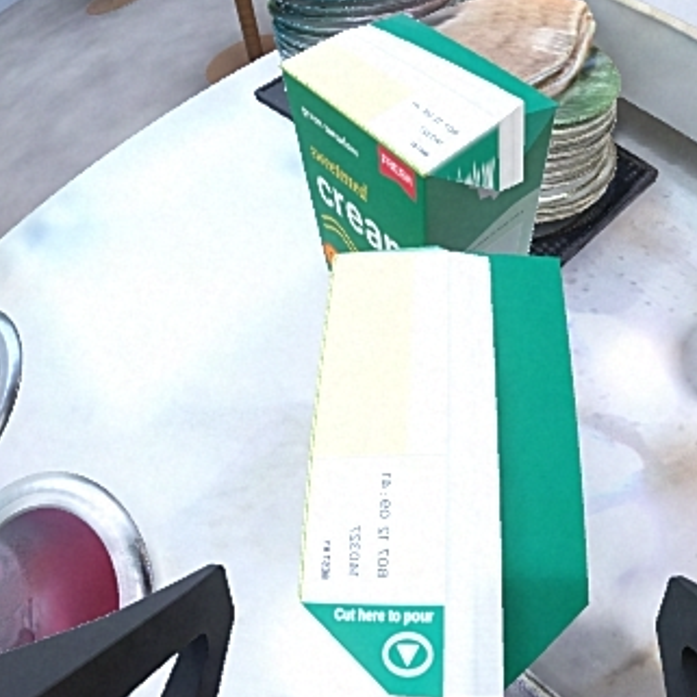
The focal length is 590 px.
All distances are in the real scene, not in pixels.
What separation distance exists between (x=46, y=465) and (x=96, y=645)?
298 millimetres

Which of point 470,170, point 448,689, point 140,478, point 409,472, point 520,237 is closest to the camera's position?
point 448,689

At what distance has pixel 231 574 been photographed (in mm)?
278

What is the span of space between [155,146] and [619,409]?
1.339 ft

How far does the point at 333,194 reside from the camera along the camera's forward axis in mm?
255

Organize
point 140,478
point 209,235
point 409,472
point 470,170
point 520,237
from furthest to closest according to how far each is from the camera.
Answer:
1. point 209,235
2. point 140,478
3. point 520,237
4. point 470,170
5. point 409,472

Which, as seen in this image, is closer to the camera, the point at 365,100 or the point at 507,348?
the point at 507,348

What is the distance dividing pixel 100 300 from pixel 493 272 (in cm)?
31.1

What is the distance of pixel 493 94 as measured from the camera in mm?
182

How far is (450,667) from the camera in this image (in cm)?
10.0

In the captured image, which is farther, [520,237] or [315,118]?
[520,237]

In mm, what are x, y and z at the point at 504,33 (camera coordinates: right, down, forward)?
(84, -186, 301)

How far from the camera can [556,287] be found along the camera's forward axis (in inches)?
5.84

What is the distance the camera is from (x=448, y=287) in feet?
0.49

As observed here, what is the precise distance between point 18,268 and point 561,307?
0.42 meters

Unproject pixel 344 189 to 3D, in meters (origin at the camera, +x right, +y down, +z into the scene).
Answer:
(-0.003, -0.066, 0.241)

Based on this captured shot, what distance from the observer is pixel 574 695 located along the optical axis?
0.22m

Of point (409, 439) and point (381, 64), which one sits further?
point (381, 64)

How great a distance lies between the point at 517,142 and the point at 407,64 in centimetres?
5.3

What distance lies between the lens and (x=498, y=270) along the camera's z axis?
15.2cm

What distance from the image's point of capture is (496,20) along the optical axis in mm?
310

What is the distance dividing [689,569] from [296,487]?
20.8cm

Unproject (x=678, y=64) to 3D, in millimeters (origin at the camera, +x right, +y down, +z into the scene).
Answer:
(207, -195, 312)
